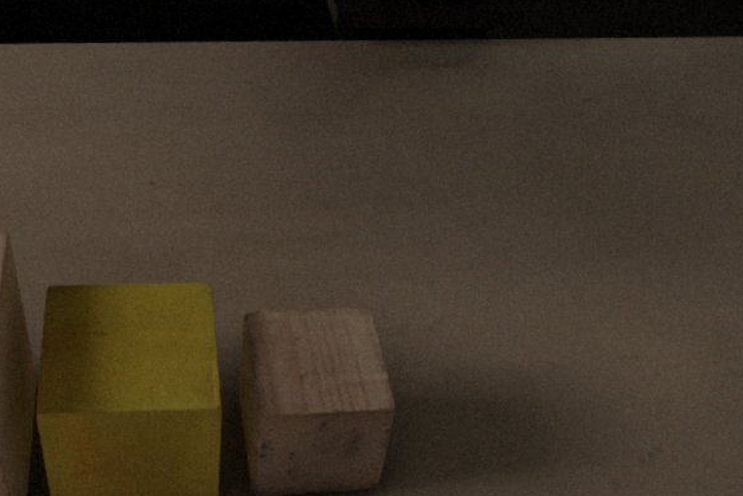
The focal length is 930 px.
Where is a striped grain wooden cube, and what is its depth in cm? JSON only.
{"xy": [305, 386], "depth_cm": 32.7}
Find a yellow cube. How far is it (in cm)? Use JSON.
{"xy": [159, 425], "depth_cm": 30.9}
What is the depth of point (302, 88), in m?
0.563
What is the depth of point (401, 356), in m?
0.410
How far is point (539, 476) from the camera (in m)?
0.369
